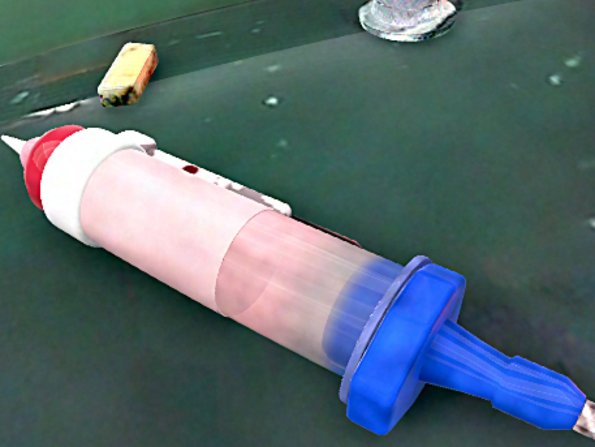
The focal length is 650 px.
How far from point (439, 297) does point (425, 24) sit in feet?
0.471

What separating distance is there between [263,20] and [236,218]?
14.1 centimetres

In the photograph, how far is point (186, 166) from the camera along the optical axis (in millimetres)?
165

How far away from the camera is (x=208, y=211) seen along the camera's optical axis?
0.140 meters

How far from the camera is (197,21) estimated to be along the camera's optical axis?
0.258m

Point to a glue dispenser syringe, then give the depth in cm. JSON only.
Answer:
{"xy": [106, 177], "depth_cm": 15.1}

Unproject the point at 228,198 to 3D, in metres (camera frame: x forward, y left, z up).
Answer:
(0.144, 0.015, 0.005)

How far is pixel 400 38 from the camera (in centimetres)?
23.1

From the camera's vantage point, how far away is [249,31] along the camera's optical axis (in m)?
0.248

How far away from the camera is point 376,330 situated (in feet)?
0.389

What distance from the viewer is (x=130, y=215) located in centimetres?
14.5

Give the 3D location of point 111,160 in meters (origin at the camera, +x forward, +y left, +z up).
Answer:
(0.154, 0.045, 0.015)

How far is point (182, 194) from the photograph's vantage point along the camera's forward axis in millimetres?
144
